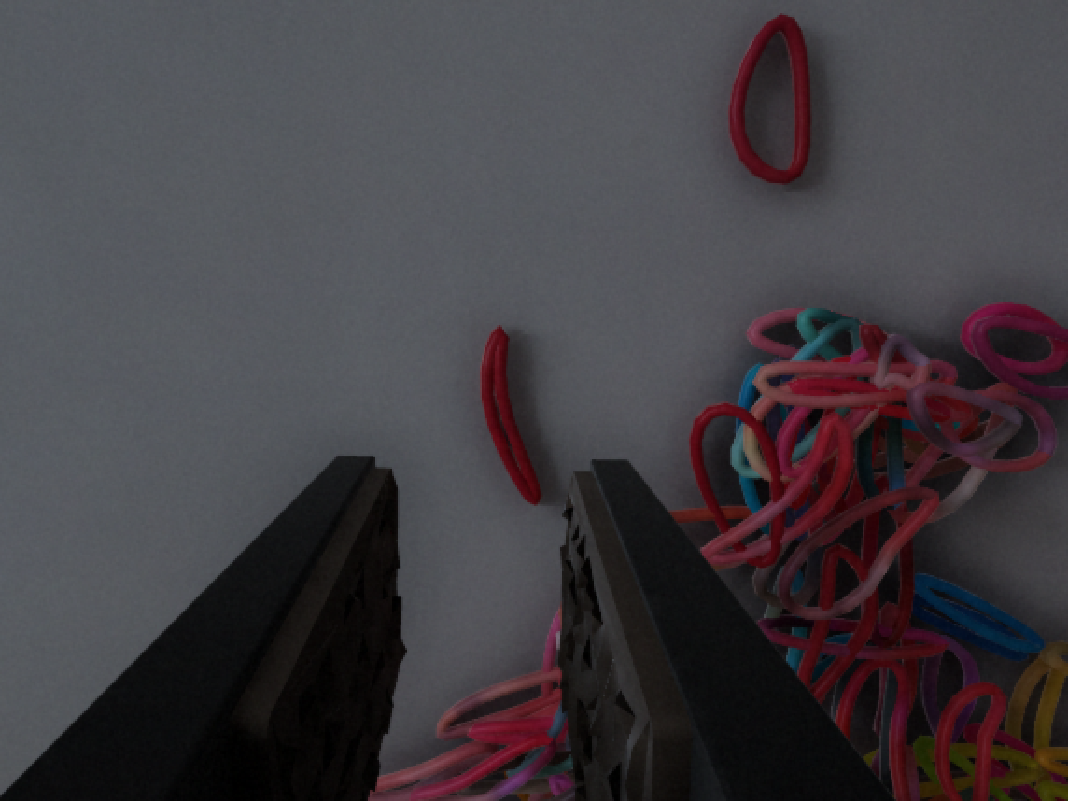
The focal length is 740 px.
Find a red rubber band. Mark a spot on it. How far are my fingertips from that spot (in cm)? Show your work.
Where the fingertips would meet: pixel (481, 573), depth ≈ 8.3 cm
Red rubber band: pixel (495, 342), depth ≈ 10.5 cm
Ahead = object depth − fingertip depth = 10.5 − 8.3 = 2.2 cm
Right of the fingertips ≈ 0.1 cm
Down from the fingertips ≈ -3.1 cm
Total distance = √(ahead² + right² + down²) = √(2.2² + 0.1² + (-3.1)²) = 3.8 cm
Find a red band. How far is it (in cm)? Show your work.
Position in the image: (800, 163)
Edge pixels: (730, 98), (810, 98)
Size in the image = 810 − 730 = 80 px
True size ≈ 1.0 cm
Depth = focal length × true size ÷ size in the image = 740 × 1.0 ÷ 80 = 9.2 cm
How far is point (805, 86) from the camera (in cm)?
9.5
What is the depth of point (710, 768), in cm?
3.4
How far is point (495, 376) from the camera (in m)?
0.106
